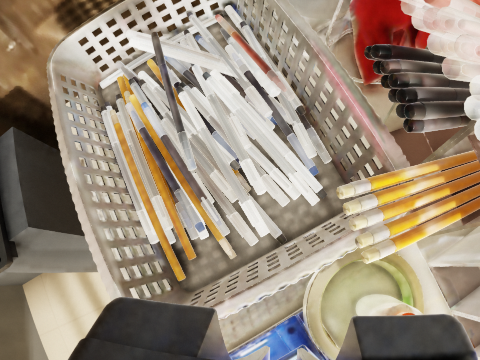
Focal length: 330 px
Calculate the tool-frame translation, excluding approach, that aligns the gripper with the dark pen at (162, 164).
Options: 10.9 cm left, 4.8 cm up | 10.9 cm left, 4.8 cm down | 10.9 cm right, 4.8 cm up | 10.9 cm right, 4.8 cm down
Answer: 10.9 cm left, 4.8 cm up
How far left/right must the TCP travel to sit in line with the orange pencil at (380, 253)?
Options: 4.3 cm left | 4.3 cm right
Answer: 4.3 cm right
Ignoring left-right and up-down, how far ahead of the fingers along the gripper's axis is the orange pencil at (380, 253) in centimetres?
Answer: 1.9 cm
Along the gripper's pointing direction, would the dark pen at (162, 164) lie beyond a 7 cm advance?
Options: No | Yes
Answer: Yes
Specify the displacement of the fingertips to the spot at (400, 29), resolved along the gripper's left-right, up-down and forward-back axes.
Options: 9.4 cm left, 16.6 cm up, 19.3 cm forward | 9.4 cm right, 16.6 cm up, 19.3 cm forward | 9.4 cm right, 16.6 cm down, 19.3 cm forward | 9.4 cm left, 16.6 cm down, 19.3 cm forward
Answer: 9.4 cm right, 16.6 cm up, 19.3 cm forward
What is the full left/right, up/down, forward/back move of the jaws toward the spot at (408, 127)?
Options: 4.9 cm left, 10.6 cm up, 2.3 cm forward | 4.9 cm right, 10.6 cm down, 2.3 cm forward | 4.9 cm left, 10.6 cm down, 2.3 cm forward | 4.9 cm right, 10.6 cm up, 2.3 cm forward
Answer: 4.9 cm right, 10.6 cm up, 2.3 cm forward
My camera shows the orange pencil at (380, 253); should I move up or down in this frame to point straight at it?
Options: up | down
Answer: up
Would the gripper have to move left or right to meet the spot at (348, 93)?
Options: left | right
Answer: right
